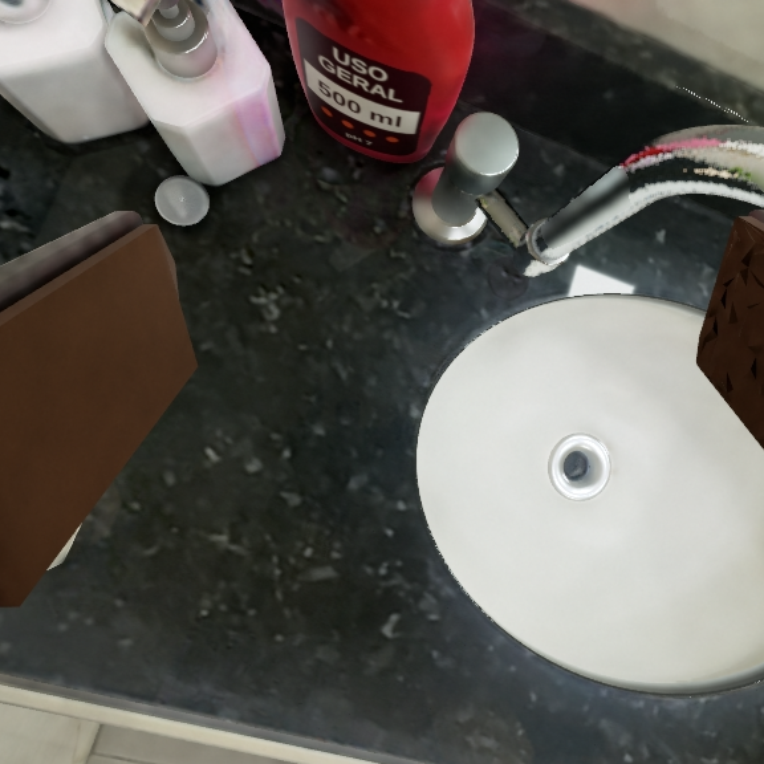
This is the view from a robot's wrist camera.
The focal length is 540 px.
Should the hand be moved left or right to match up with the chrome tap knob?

Right, no doubt.

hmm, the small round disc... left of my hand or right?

From what I can see, left.

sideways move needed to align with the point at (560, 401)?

For the point at (560, 401): 10.0 cm right.

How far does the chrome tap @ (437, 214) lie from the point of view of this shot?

Maybe 32.2 cm.

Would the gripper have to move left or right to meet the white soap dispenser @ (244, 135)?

The white soap dispenser @ (244, 135)? left.

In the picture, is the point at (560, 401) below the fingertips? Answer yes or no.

Yes.

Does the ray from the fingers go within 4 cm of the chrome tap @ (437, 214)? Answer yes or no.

no

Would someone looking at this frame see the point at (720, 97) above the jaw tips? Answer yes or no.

Yes.

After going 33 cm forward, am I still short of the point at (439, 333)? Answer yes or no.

no

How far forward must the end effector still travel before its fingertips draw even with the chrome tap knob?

Estimated 18.4 cm.

